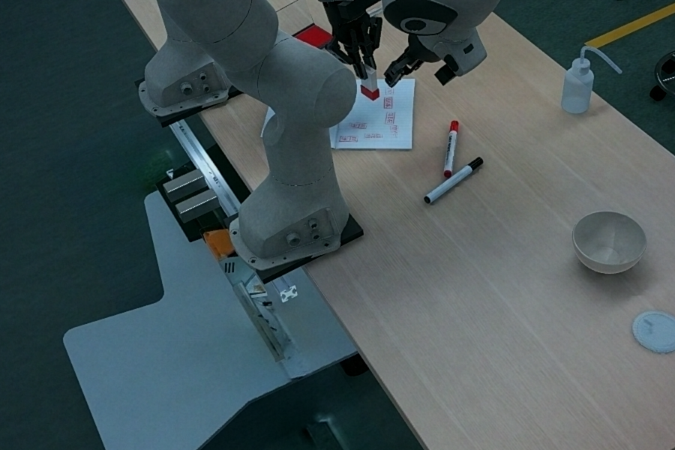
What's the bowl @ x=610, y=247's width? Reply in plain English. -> roughly 0.4 feet
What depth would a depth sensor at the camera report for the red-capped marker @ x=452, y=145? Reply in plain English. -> I'd estimate 5.1 feet.
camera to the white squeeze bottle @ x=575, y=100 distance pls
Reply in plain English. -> About 5.2 feet.
